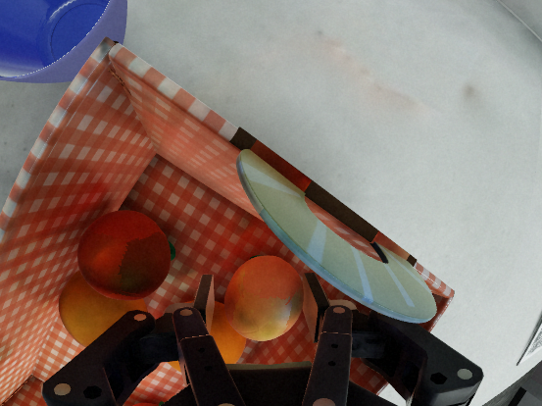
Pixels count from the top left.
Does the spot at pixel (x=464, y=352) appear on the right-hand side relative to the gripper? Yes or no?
Yes.
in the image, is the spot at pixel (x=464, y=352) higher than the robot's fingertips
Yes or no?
No.
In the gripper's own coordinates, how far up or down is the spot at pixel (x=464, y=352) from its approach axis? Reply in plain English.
Move 18.1 centimetres down.
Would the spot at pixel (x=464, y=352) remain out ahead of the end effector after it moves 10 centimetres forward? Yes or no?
No.
